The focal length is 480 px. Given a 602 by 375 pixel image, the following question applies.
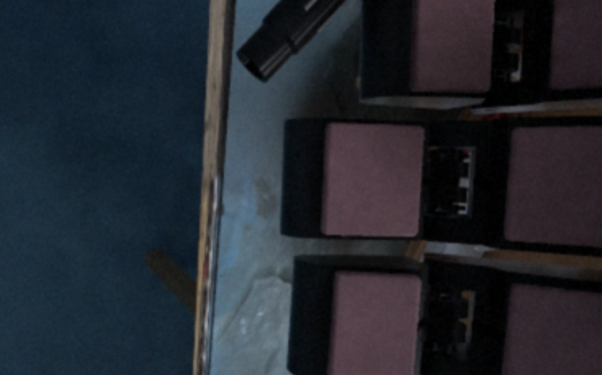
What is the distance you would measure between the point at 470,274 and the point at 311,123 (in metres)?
0.049

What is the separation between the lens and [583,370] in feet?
0.327

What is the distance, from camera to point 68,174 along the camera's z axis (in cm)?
94.4

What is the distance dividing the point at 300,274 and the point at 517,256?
432 millimetres

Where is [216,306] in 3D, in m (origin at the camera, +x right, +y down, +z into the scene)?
(-0.056, 0.078, 0.305)

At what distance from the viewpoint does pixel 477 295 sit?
0.112m

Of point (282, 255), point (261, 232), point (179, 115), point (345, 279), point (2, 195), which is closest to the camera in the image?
point (345, 279)

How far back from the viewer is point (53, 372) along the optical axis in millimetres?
1089

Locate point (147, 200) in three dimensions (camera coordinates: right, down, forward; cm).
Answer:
(-37.0, 3.1, 110.2)

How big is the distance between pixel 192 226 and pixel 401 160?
1.170 meters

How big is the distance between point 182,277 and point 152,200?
0.201 meters

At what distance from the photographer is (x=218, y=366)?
0.329 meters

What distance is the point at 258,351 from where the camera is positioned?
0.356 metres

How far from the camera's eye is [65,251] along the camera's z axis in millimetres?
999

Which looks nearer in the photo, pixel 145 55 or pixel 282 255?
pixel 282 255

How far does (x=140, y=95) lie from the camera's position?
998 millimetres

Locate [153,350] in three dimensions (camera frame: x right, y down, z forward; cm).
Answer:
(-42.2, 46.5, 129.4)

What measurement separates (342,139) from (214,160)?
0.173 meters

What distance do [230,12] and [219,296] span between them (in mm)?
172

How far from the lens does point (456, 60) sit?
0.112 metres

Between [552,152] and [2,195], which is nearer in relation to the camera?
[552,152]

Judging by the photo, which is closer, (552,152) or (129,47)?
(552,152)

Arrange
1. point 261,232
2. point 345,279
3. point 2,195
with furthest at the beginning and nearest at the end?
point 2,195, point 261,232, point 345,279
